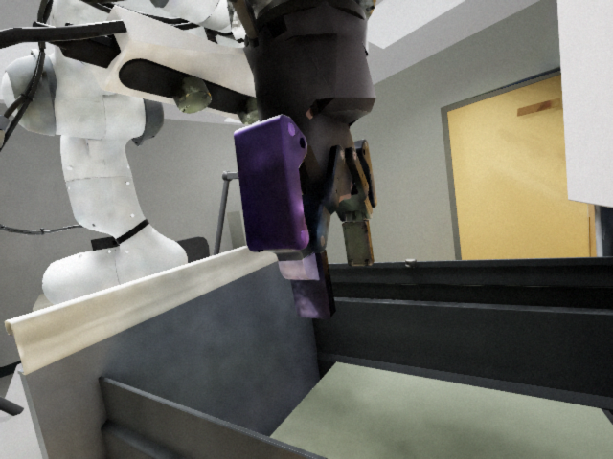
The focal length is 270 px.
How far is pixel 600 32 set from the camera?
0.222m

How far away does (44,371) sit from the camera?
17.3 cm

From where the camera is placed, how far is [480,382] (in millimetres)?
360

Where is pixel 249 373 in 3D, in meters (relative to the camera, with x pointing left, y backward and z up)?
(0.070, -0.331, -0.176)

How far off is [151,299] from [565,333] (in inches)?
17.36

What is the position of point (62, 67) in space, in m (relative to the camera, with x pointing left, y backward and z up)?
(0.355, -0.395, 0.236)

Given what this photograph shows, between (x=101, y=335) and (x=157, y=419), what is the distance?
0.263 ft

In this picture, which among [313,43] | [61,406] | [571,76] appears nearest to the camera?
[313,43]

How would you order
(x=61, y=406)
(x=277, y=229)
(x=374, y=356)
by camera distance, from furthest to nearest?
(x=374, y=356) > (x=61, y=406) > (x=277, y=229)

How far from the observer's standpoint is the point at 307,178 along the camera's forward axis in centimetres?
15.8

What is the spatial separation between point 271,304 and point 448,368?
0.263m

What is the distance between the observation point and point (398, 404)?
314mm

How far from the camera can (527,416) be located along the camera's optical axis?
0.278m

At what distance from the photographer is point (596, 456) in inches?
8.91

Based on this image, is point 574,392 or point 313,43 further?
point 574,392

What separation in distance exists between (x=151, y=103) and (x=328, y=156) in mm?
489

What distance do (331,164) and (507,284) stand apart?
0.309m

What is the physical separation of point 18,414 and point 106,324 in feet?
3.224

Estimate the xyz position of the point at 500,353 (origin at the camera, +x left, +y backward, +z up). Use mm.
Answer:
(-247, -345, -158)

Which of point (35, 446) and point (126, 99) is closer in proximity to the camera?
point (126, 99)

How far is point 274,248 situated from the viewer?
121mm

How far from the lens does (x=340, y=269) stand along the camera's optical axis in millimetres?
434
